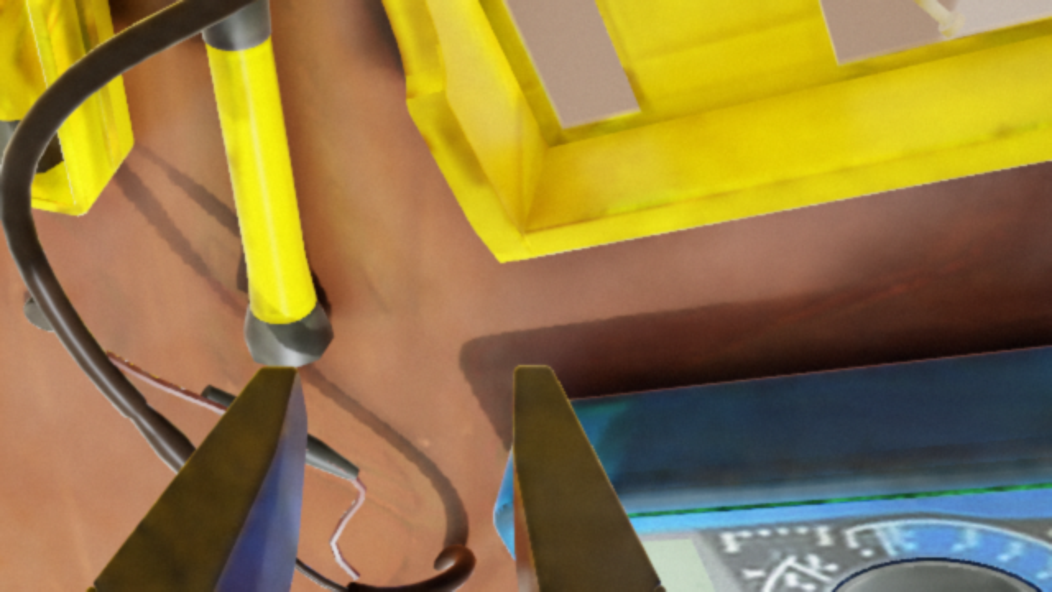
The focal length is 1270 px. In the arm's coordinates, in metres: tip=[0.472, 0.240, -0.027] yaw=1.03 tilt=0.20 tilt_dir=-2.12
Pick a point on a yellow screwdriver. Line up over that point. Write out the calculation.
Yellow screwdriver: pixel (295, 331)
Where the gripper would land: (489, 174)
Error right in the picture ≈ -0.028 m
Error up in the picture ≈ -0.026 m
Picture right, in the arm's axes = (cos(yaw), sin(yaw)) = (cos(1.03), sin(1.03)) = (0.515, 0.857)
Picture up, in the arm's axes = (-sin(yaw), cos(yaw)) = (-0.857, 0.515)
Move = error right × picture right + error up × picture up = -0.028 × (0.515, 0.857) + (-0.026) × (-0.857, 0.515) = (0.008, -0.037) m
Target = tip + move = (0.472, 0.240) + (0.008, -0.037) = (0.480, 0.203) m
Distance to move = √(0.008² + (-0.037)²) = 0.038 m
Already lined up (within 0.02 m)? 0.038 ≥ 0.02, so no
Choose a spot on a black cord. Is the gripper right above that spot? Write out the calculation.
Black cord: pixel (43, 280)
Where the gripper would land: (489, 174)
Error right in the picture ≈ -0.047 m
Error up in the picture ≈ 0.002 m
Picture right, in the arm's axes = (cos(yaw), sin(yaw)) = (cos(1.03), sin(1.03)) = (0.515, 0.857)
Picture up, in the arm's axes = (-sin(yaw), cos(yaw)) = (-0.857, 0.515)
Move = error right × picture right + error up × picture up = -0.047 × (0.515, 0.857) + 0.002 × (-0.857, 0.515) = (-0.026, -0.039) m
Target = tip + move = (0.472, 0.240) + (-0.026, -0.039) = (0.446, 0.201) m
Distance to move = √((-0.026)² + (-0.039)²) = 0.047 m
Lined up (within 0.02 m)? 0.047 ≥ 0.02, so no
